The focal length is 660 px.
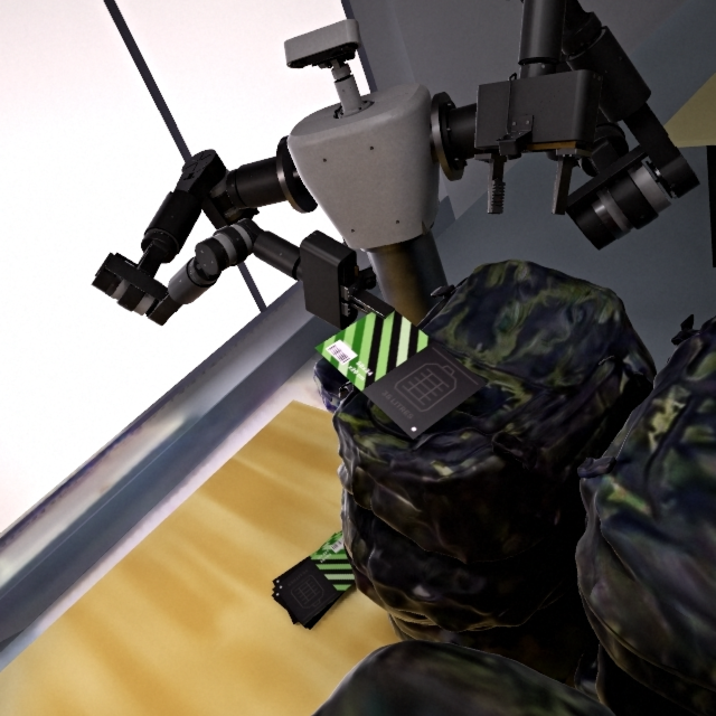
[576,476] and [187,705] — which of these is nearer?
[576,476]

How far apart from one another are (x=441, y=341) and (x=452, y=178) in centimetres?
46.1

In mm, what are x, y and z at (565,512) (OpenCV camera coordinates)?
(283, 211, 892)

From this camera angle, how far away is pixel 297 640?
136.2cm

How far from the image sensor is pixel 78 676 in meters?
1.484

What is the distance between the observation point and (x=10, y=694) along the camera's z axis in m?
1.510

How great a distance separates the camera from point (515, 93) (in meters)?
0.766

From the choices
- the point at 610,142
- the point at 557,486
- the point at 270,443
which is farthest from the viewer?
the point at 270,443

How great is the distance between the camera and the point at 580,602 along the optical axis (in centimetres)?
102.7

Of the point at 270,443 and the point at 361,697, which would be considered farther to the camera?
the point at 270,443

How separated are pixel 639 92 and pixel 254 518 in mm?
1311

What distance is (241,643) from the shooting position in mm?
1403

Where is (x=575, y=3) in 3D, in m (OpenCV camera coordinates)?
(0.266, -0.433, 0.801)

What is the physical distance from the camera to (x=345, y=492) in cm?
105.1

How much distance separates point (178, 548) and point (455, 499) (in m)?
1.111

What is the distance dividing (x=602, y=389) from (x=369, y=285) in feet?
1.204

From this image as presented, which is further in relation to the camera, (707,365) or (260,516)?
(260,516)

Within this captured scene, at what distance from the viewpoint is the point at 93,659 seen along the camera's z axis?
1.508 m

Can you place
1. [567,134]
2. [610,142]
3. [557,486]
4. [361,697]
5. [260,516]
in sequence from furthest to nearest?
[260,516] > [610,142] > [557,486] > [567,134] > [361,697]

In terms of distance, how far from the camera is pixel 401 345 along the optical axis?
0.918 meters

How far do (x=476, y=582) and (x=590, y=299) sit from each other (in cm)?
42.9

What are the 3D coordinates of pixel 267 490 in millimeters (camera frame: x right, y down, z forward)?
(-244, 358, 1771)

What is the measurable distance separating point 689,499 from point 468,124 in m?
0.862
